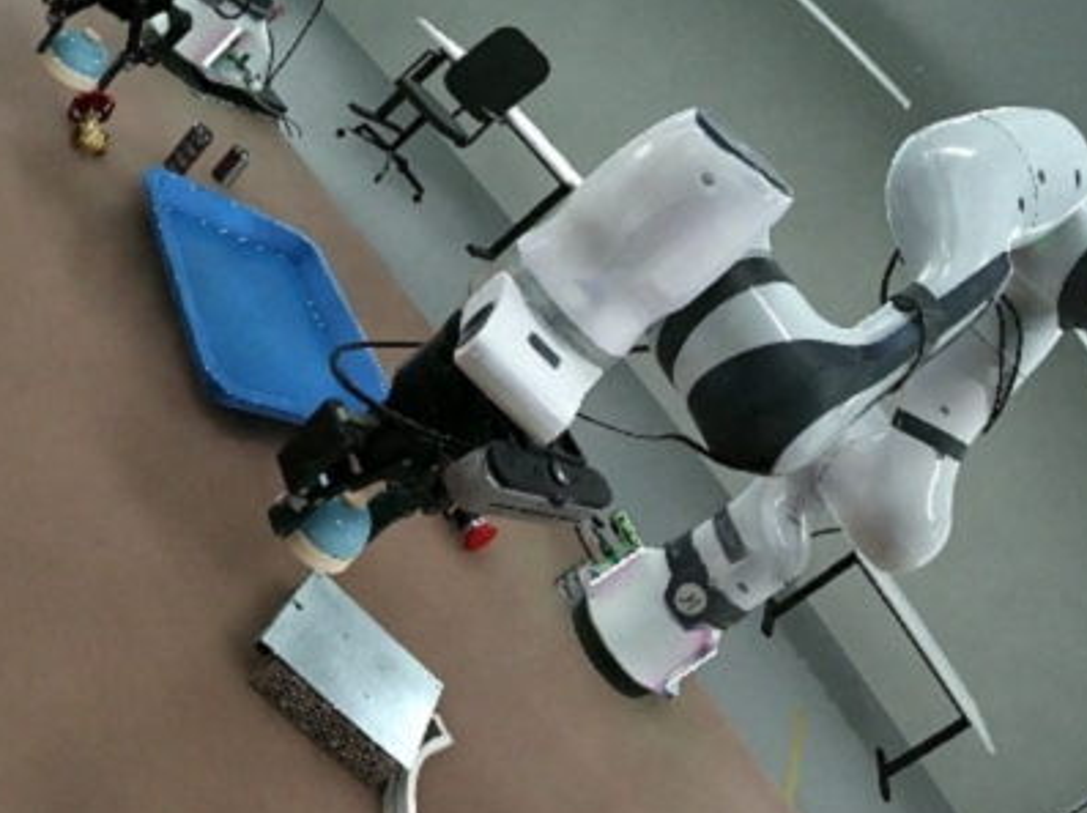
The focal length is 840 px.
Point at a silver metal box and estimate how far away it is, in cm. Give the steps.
Position in the image: (340, 641)
Edge pixels: (274, 617), (417, 752)
Apparent size = √((417 - 274)² + (752 - 617)²) = 197 px
Actual size ≈ 13.0 cm
Depth = focal length · actual size / apparent size = 840 · 13.0 / 197 = 55.4 cm
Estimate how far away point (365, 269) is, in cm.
112.2
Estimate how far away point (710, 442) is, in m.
0.468
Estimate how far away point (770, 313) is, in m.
0.445
